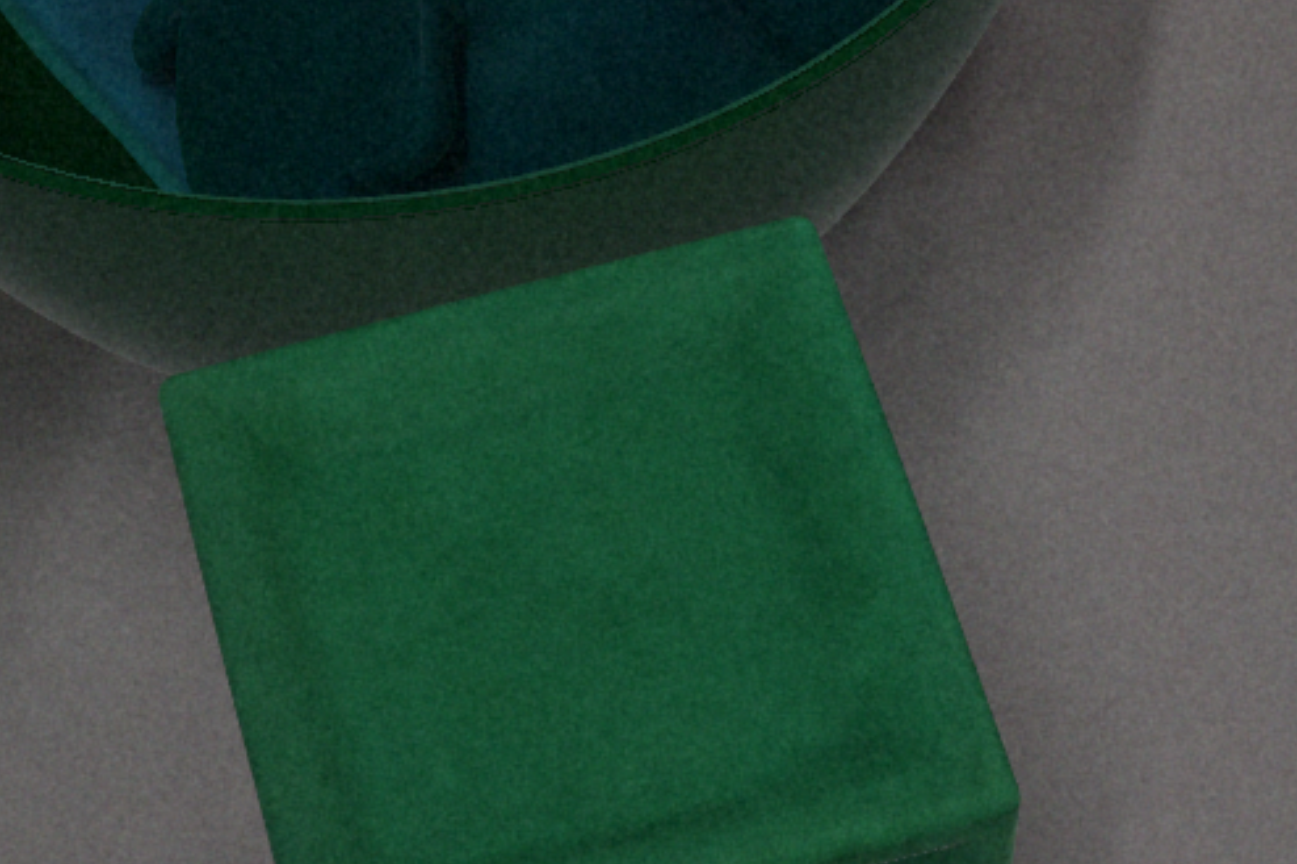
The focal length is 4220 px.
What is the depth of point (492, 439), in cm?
32.6
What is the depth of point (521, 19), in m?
0.396
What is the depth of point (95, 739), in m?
0.432
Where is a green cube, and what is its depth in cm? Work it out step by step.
Position in the image: (681, 639)
Opposite edges: (260, 810), (963, 634)
Span in the image = sqrt((963 - 260)**2 + (810 - 634)**2) = 725 px
Physical span ~ 5.3 cm
Depth = focal length * physical span / span in the image = 4220 * 5.3 / 725 = 30.8 cm
